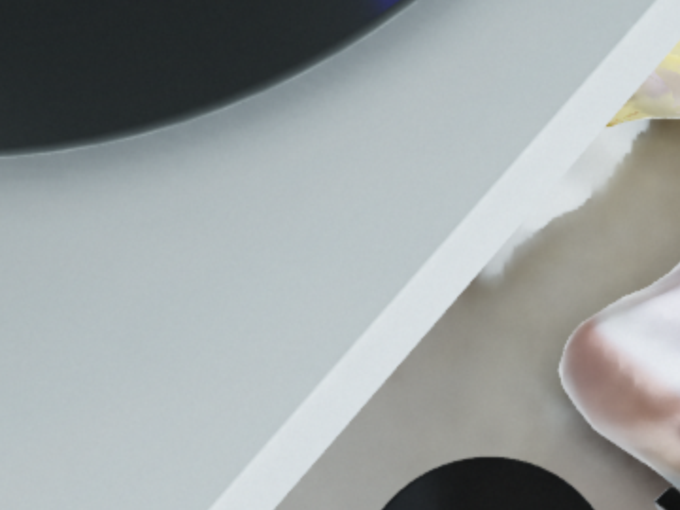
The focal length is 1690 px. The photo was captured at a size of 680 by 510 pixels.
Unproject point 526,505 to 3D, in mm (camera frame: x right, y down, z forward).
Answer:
(46, 62, 420)

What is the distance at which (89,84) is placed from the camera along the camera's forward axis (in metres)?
0.235

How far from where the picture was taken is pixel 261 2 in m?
0.231

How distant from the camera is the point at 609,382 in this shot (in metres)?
0.521

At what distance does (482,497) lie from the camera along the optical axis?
423 mm

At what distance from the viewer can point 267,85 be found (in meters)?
0.248

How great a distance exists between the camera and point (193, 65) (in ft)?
0.777

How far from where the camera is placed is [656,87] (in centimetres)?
55.1

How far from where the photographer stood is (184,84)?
9.46 inches

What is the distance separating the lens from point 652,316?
0.517 metres
